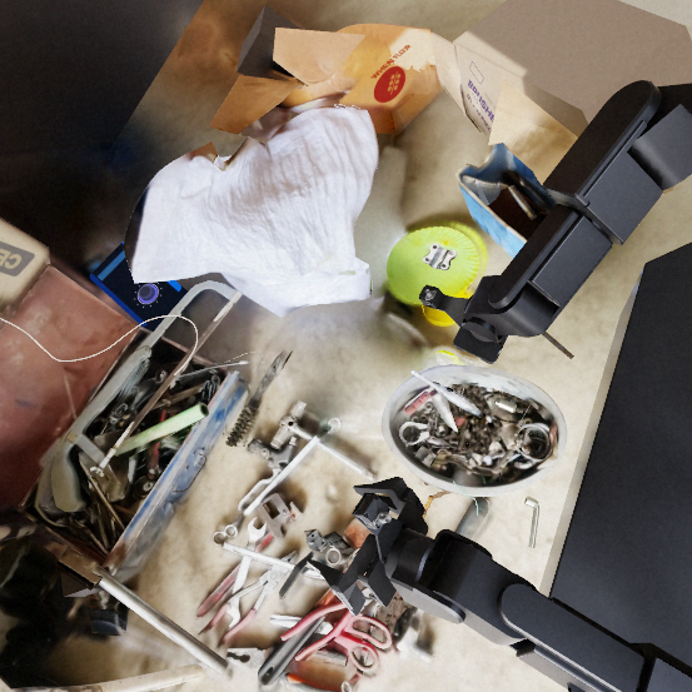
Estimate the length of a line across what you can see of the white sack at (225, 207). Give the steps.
Physical size ≈ 35.0 cm
Opposite edges: (136, 203), (359, 213)
Apparent size = √((359 - 136)² + (213 - 203)²) = 223 px
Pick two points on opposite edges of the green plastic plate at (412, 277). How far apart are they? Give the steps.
Physical size ≈ 17.3 cm
Opposite edges: (386, 273), (477, 254)
Apparent size = √((477 - 386)² + (273 - 254)²) = 93 px
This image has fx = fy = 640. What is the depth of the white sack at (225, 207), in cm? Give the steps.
Distance from the camera = focal length · physical size / apparent size = 640 · 35.0 / 223 = 100.4 cm
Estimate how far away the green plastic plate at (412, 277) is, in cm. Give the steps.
Distance from the camera = focal length · physical size / apparent size = 640 · 17.3 / 93 = 119.1 cm
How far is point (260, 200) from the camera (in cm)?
100.5
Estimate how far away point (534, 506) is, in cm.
101.6
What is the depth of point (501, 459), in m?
1.007
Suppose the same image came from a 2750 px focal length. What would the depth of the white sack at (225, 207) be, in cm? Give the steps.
Distance from the camera = focal length · physical size / apparent size = 2750 · 35.0 / 223 = 431.6 cm
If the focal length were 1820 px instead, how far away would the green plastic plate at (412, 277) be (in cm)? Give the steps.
Distance from the camera = focal length · physical size / apparent size = 1820 · 17.3 / 93 = 338.6 cm
